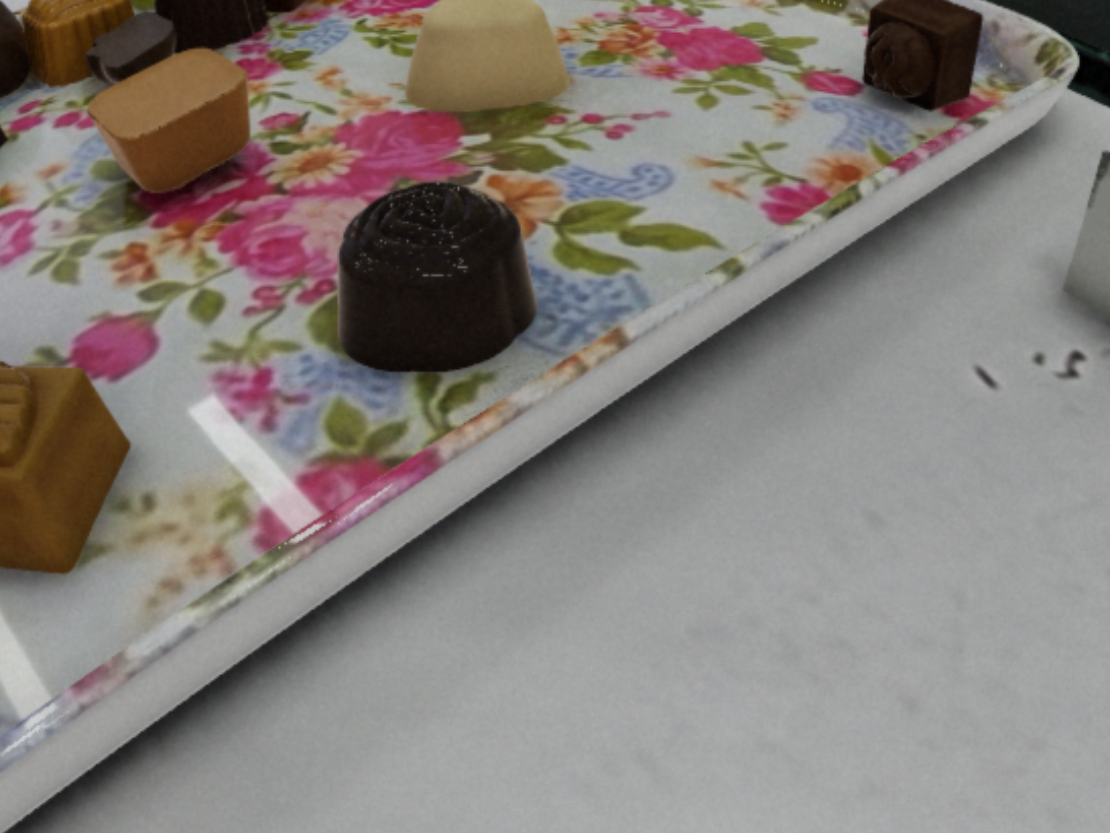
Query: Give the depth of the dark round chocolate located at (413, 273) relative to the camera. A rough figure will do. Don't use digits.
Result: thirteen centimetres
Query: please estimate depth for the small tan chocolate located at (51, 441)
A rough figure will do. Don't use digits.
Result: ten centimetres
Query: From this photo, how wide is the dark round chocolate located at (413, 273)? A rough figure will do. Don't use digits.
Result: three centimetres
